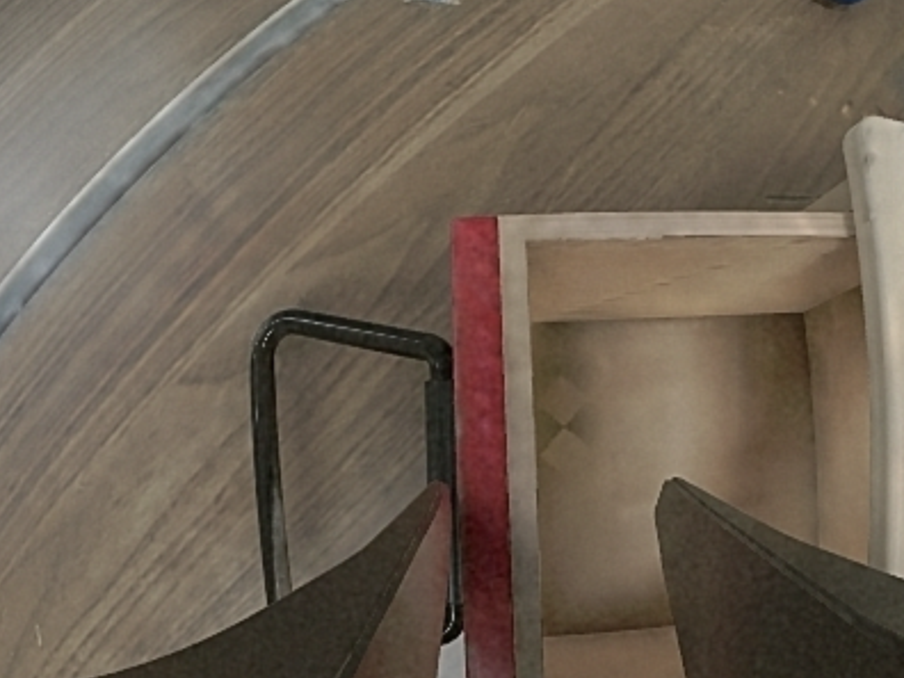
- range to pixel <818, 12> from gripper tips: 27.0 cm
- range to pixel <466, 46> from gripper tips: 18.8 cm
